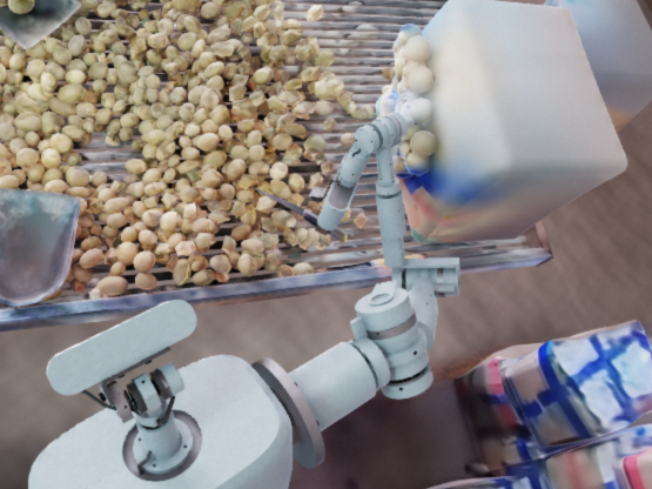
Measured from the camera, the metal scoop at pixel (x=42, y=239) is 1.3 meters away.
Depth comparison of the large white container at pixel (x=511, y=124) and the surface at (x=434, y=427): the farther is the surface at (x=434, y=427).
Of the two, the surface at (x=102, y=389) and the surface at (x=556, y=355), the farther is the surface at (x=556, y=355).
From where the picture was taken, the rectangular package at pixel (x=598, y=380) is about 2.1 meters away.
Between the dark flat blade at pixel (x=303, y=213) and the large white container at pixel (x=511, y=124), the distance is 0.5 meters.
Along the optical axis, the surface at (x=495, y=332) is offset behind the surface at (x=287, y=95) by 1.0 meters.
